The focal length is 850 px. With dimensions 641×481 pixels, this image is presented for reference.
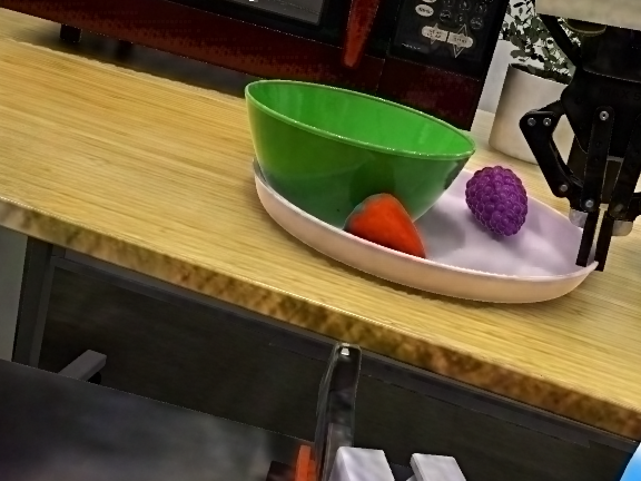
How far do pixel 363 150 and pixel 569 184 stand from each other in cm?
14.4

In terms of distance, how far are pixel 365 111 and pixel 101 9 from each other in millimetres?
340

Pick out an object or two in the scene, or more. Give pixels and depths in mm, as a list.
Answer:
- purple toy (497, 210): 604 mm

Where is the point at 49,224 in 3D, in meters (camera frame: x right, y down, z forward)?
(-0.151, -0.009, 0.475)

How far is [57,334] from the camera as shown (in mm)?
1956

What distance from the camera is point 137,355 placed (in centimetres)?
195.1

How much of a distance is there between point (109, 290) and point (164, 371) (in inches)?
15.84

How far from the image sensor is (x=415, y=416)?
1.98 meters

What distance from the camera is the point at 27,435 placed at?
0.34 metres

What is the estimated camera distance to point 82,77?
2.562ft

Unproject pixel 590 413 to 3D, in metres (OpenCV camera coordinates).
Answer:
(0.137, 0.088, 0.425)

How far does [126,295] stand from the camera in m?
2.22

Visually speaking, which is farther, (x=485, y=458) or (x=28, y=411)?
(x=485, y=458)

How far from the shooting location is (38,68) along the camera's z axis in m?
0.77

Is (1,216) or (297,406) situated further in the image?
(297,406)

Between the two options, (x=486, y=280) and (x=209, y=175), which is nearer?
(x=486, y=280)

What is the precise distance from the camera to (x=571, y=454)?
1984mm

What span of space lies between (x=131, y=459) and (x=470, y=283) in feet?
0.73
